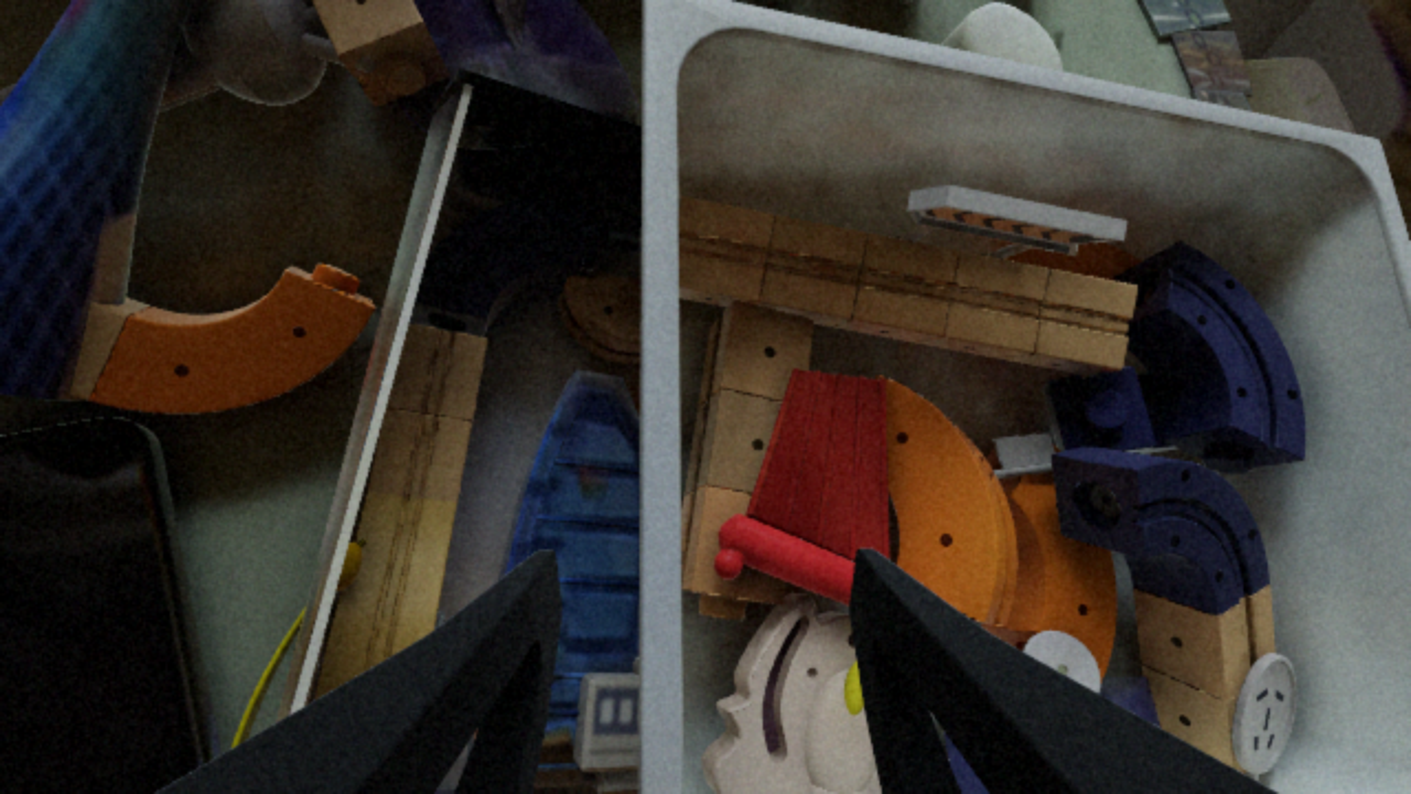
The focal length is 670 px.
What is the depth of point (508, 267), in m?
0.300
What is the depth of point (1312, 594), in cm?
27.0
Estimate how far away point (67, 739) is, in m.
0.226
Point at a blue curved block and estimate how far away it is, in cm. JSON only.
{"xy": [1209, 358], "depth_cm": 26.7}
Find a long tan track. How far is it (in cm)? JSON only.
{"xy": [744, 256], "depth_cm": 25.0}
